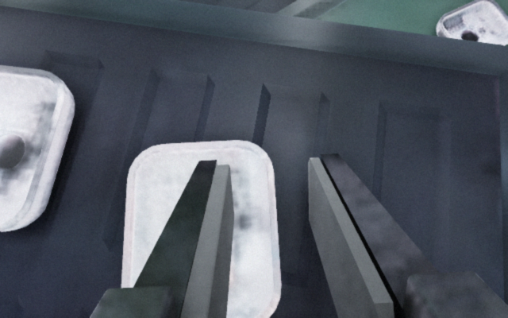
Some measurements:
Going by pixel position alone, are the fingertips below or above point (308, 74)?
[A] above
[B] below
[B]
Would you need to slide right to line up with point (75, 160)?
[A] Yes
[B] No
[B]
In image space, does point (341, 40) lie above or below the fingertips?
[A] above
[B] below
[A]
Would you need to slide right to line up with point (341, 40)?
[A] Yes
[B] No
[A]
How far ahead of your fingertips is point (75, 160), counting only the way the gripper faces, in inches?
0.7 in
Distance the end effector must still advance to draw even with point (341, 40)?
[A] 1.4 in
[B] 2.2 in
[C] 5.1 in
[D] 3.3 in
[A]
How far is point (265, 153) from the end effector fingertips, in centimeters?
0.9 cm
